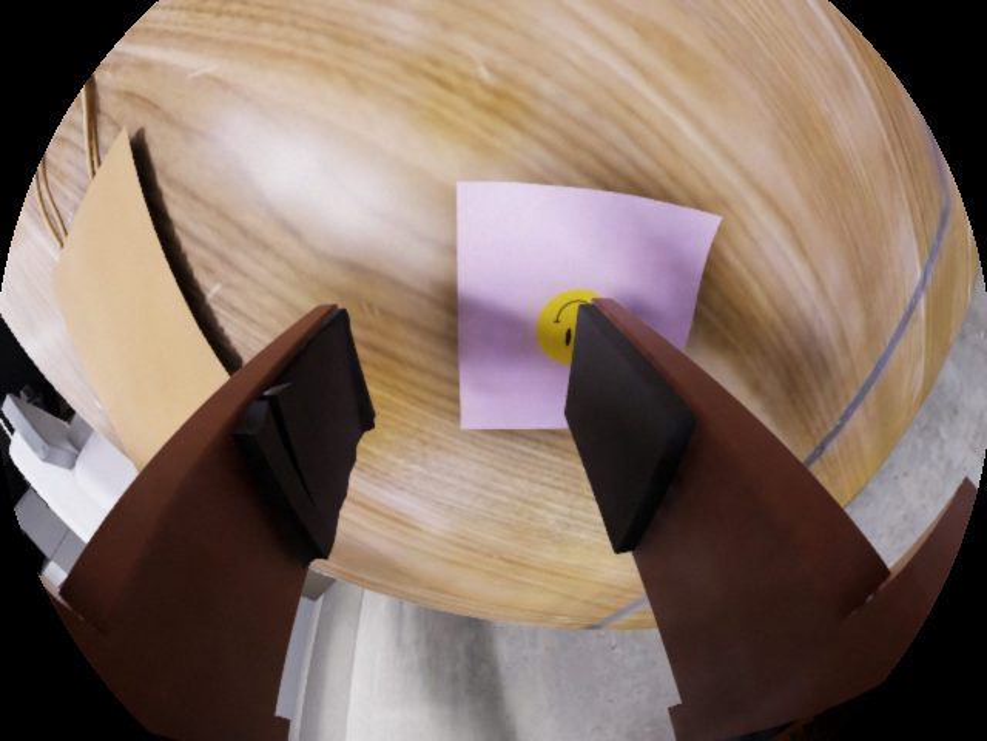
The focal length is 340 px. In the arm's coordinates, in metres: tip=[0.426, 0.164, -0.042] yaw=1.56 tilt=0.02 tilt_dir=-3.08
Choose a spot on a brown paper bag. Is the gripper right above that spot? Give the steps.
Brown paper bag: pixel (127, 355)
Where the gripper would land: (466, 309)
Gap right in the picture ≈ -0.148 m
Gap up in the picture ≈ -0.007 m
Picture right, in the arm's axes = (cos(yaw), sin(yaw)) = (cos(1.56), sin(1.56)) = (0.011, 1.000)
Picture up, in the arm's axes = (-sin(yaw), cos(yaw)) = (-1.000, 0.011)
Move = gap right × picture right + gap up × picture up = -0.148 × (0.011, 1.000) + (-0.007) × (-1.000, 0.011) = (0.005, -0.148) m
New position = tip + move = (0.426, 0.164) + (0.005, -0.148) = (0.431, 0.016) m
Length of the move = √(0.005² + (-0.148)²) = 0.148 m
Lined up (within 0.02 m)? 0.148 ≥ 0.02, so no
